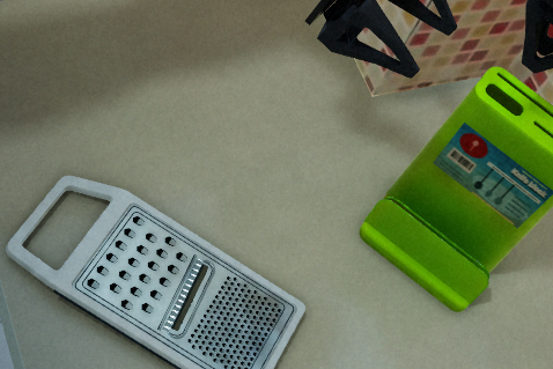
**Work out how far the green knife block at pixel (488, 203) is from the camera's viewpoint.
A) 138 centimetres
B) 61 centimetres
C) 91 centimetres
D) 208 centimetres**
C)

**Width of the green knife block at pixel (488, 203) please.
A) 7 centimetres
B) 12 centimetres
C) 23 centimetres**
B)

